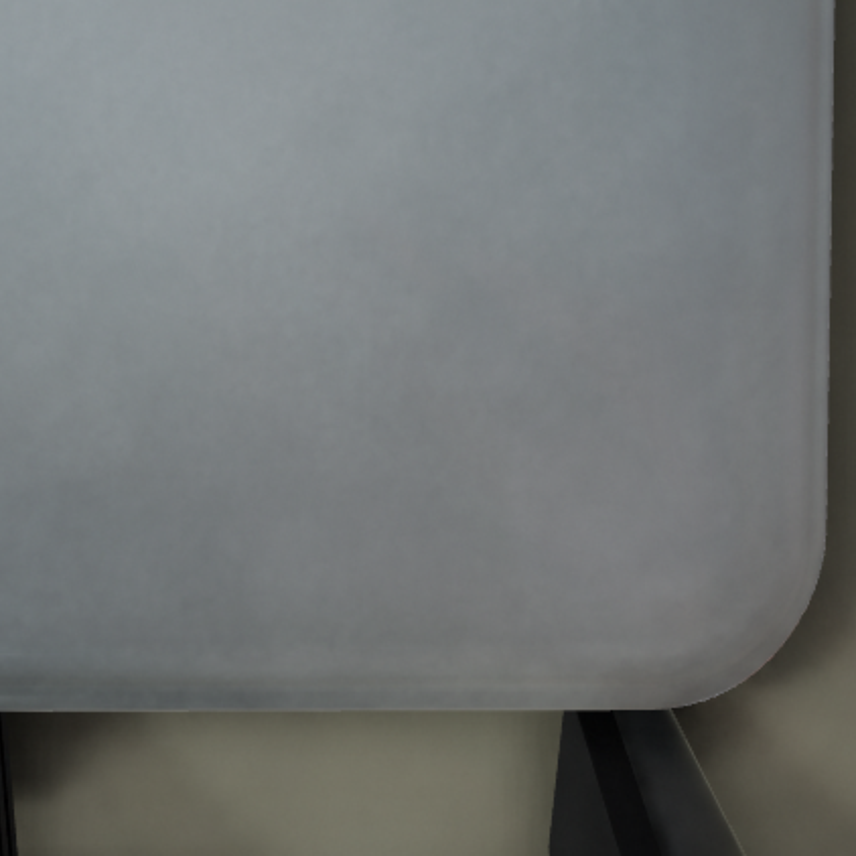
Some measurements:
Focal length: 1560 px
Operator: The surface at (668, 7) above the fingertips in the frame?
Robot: yes
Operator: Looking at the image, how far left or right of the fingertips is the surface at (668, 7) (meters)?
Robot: right: 0.029 meters
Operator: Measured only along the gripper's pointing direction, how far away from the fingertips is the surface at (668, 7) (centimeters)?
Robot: 0.5 centimeters
